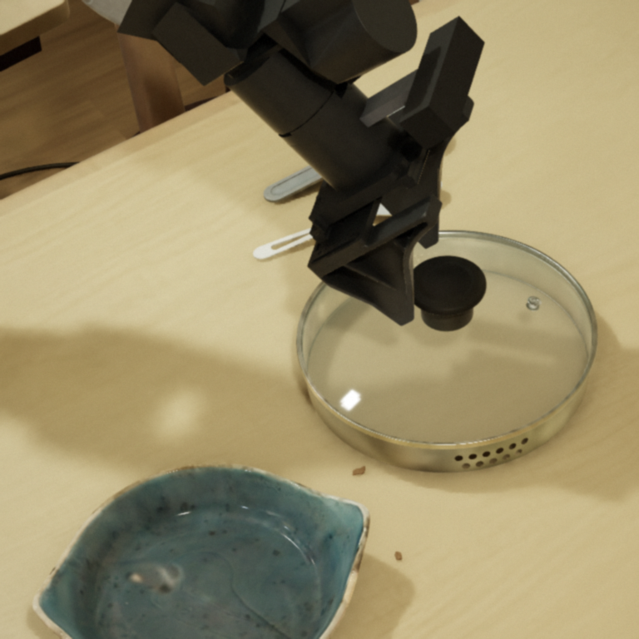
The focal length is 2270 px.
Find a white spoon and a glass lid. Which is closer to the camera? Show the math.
White spoon: at (261, 251), depth ≈ 166.6 cm
Glass lid: at (509, 354), depth ≈ 151.4 cm
Compare the depths: 151.4 < 166.6
Closer to the camera: glass lid
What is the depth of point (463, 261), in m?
1.53
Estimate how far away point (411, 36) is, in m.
1.39
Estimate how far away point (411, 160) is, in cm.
142.5
